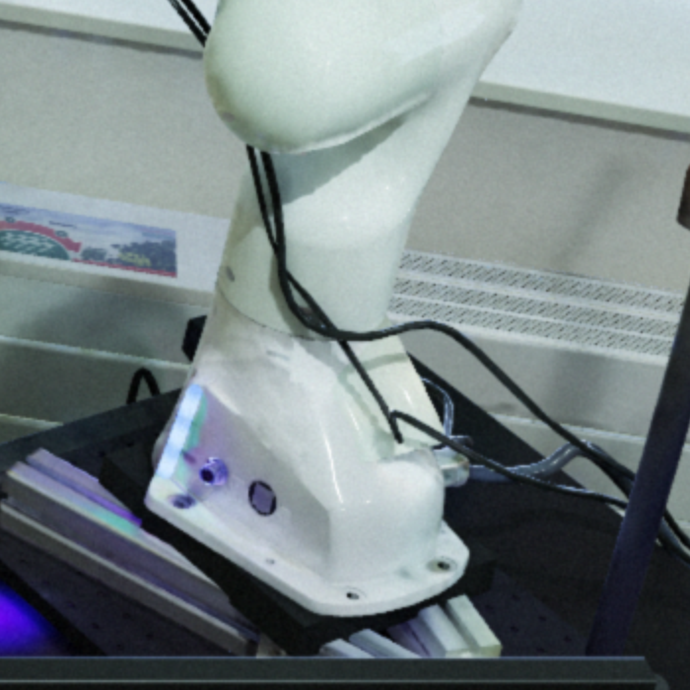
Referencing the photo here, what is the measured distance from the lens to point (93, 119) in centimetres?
346.5

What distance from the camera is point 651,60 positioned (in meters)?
3.537

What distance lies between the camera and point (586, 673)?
2.190 m

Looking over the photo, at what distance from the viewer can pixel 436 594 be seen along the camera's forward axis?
9.023 ft

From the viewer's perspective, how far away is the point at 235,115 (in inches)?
101.21

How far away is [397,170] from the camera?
268.4 cm

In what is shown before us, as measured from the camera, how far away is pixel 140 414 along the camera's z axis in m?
2.993

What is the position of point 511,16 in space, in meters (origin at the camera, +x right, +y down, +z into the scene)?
(0.103, -0.204, 2.698)

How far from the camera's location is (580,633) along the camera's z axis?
9.352ft

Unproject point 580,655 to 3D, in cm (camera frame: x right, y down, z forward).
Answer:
(15.3, 20.2, 282.9)

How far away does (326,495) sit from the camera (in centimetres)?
270.0

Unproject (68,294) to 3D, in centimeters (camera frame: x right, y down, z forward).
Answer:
(-21.8, -4.0, 340.8)
